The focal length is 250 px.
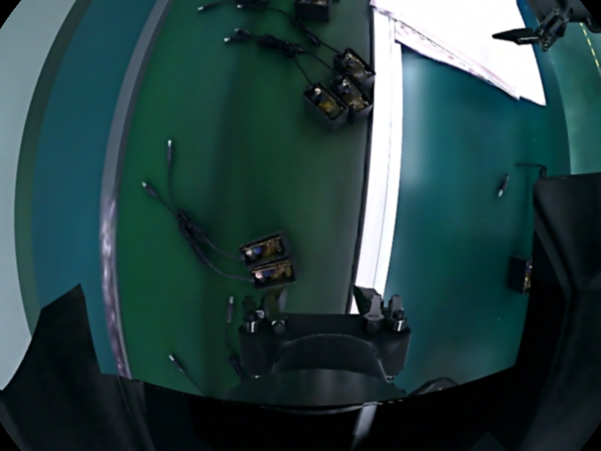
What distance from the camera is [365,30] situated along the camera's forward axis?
27.1 centimetres

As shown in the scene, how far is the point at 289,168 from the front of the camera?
11.58 inches

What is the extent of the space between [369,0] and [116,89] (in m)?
0.457

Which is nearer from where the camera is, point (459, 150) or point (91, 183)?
point (459, 150)

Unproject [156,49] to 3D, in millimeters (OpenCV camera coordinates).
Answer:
(-251, -305, 302)

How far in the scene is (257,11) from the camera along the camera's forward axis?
28.3 centimetres

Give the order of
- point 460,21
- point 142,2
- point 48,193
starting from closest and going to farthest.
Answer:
point 460,21
point 142,2
point 48,193

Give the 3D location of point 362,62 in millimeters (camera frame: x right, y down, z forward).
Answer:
(73, -192, 241)

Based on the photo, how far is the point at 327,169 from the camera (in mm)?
290

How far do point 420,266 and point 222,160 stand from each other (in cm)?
28.7

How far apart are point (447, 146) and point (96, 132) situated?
570 mm

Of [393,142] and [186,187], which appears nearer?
[393,142]

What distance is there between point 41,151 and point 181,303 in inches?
21.64

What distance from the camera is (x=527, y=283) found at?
0.241 meters

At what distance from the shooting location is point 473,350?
28.4cm

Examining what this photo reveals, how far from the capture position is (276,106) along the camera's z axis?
29.0cm

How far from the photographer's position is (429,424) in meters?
0.012

